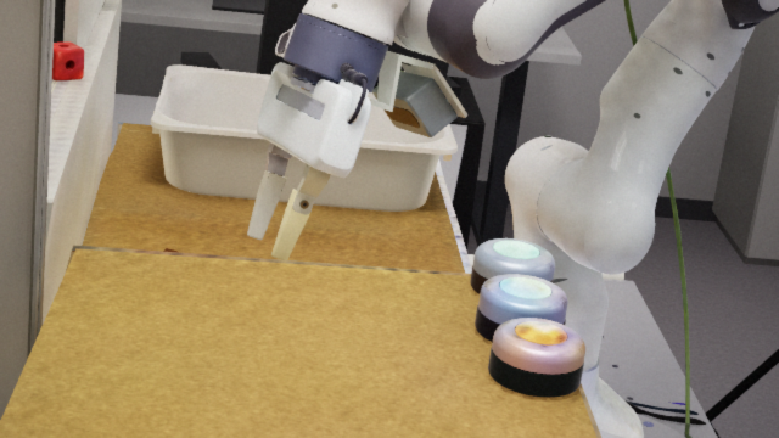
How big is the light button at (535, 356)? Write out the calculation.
True size ≈ 7.2 cm
Edge pixels: (490, 349), (584, 365)
Size in the image = √((584 − 490)² + (365 − 349)²) = 95 px
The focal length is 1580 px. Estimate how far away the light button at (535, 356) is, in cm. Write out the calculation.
Depth = focal length × true size / size in the image = 1580 × 7.2 / 95 = 119.7 cm
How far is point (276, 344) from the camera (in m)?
1.230
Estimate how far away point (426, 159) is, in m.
2.114
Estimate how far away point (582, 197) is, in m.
1.736
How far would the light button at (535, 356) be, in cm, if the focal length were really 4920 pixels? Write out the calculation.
Depth = focal length × true size / size in the image = 4920 × 7.2 / 95 = 372.9 cm
